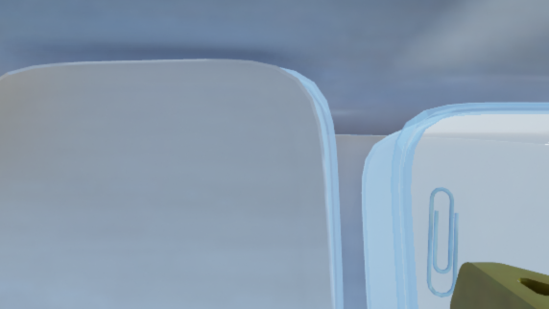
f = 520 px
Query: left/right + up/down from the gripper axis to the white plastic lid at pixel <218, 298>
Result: The offset is 0.5 cm to the right and 1.3 cm down.
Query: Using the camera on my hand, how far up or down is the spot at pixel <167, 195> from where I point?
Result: It's 0.4 cm up.
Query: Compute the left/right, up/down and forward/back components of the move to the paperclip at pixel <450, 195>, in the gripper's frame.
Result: In the gripper frame, the offset from the fingertips to the paperclip at pixel <450, 195> is 7.5 cm to the right, 2.1 cm down and 5.5 cm forward.
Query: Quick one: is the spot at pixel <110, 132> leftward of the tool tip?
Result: yes
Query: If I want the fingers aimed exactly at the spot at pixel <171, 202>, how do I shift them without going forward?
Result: Move 0.5 cm to the left and 0.3 cm up to align with the spot at pixel <171, 202>.
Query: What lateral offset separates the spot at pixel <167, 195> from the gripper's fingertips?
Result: It's 0.6 cm to the left.
